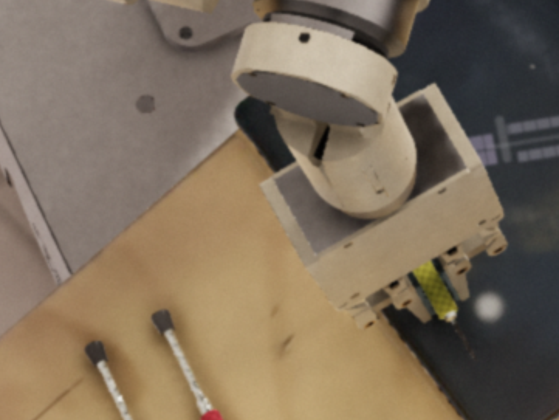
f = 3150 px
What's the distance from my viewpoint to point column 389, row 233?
4.1 ft.
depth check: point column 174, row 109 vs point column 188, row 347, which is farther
Point column 174, row 109.
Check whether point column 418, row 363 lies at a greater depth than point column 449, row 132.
Yes.
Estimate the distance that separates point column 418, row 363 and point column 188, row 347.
0.3 ft.
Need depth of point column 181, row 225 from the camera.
4.8 ft.
